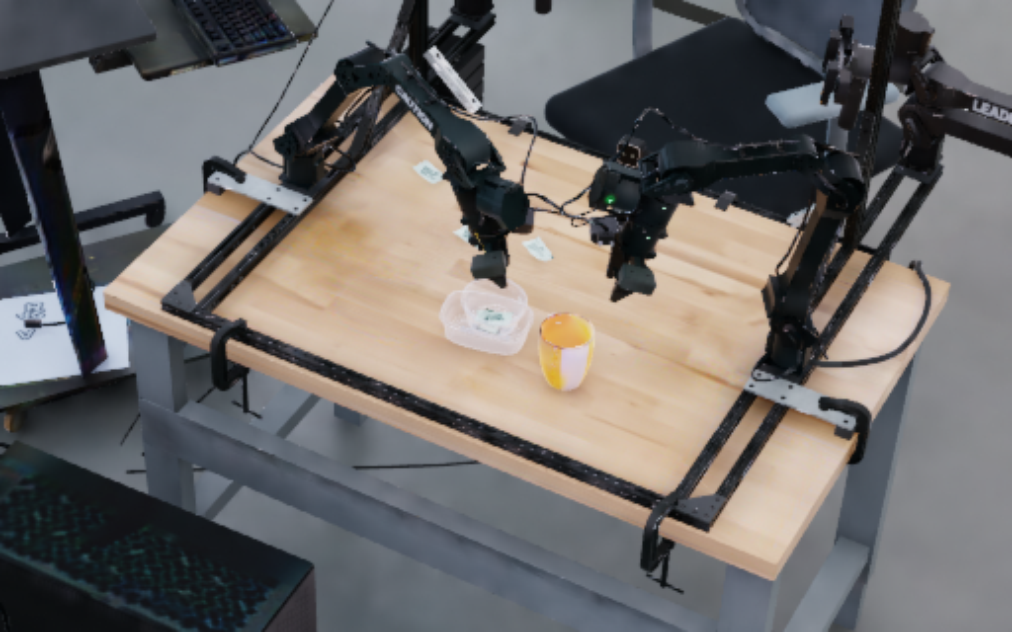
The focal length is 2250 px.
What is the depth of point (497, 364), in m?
3.637
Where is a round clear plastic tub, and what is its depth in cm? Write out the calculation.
Position in the image: (469, 299)
Edge pixels: (462, 307), (527, 307)
Size in the image = 527 − 462 = 65 px
Actual size ≈ 10.7 cm
Distance from the camera = focal length × actual size / size in the image = 2250 × 10.7 / 65 = 370.4 cm
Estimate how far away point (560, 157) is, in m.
4.054
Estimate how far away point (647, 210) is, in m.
3.368
